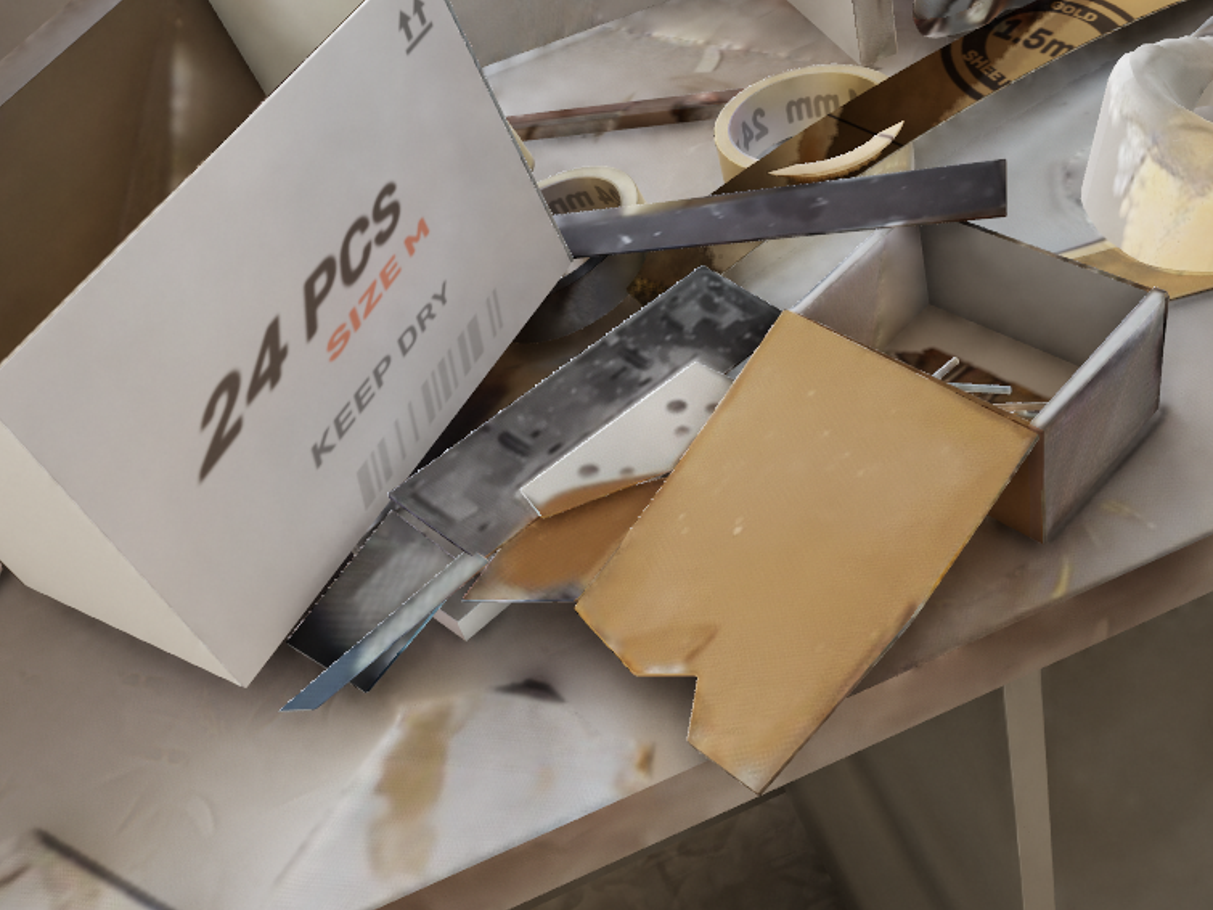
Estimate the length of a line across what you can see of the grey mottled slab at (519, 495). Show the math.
True span ≈ 8.4 cm
Opposite edges: (472, 431), (587, 589)
Apparent span = √((587 − 472)² + (589 − 431)²) = 195 px
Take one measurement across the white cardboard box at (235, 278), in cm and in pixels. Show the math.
True span ≈ 27.1 cm
Opposite edges: (8, 53), (420, 461)
Apparent span = √((420 − 8)² + (461 − 53)²) = 580 px
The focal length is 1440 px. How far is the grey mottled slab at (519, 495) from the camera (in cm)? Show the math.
Distance = focal length × true span / apparent span = 1440 × 8.4 / 195 = 62.0 cm
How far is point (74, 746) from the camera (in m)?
0.613
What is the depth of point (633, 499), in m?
0.587
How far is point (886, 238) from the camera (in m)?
0.633
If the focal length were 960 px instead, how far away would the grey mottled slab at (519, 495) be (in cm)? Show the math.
Distance = focal length × true span / apparent span = 960 × 8.4 / 195 = 41.4 cm
